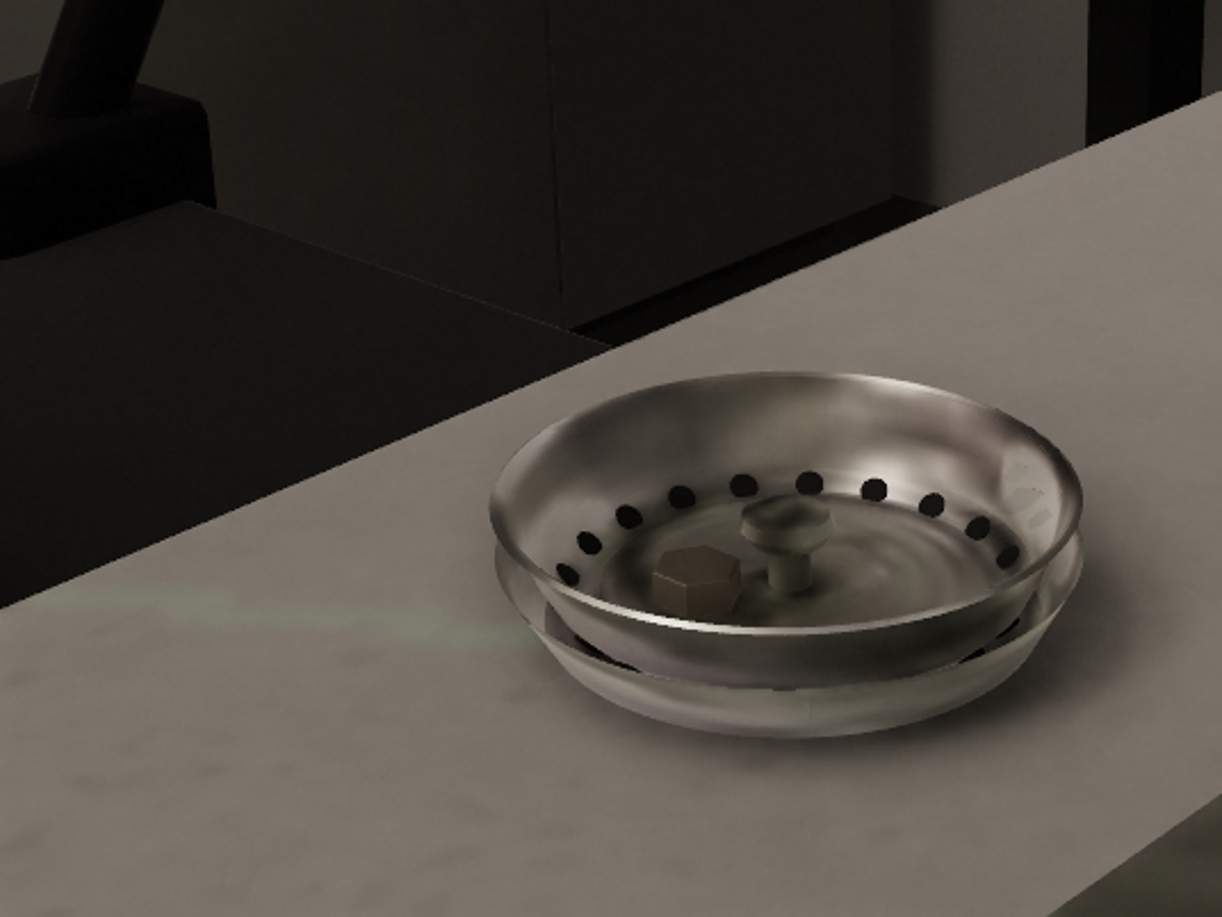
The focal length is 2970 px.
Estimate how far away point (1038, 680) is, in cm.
37.2
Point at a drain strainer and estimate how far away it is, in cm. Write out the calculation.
Position in the image: (853, 500)
Edges: (495, 555), (1082, 555)
Apparent size = 1082 − 495 = 587 px
Real size ≈ 7.8 cm
Depth = focal length × real size / apparent size = 2970 × 7.8 / 587 = 39.5 cm
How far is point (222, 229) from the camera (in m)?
0.754
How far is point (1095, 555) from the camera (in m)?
0.403
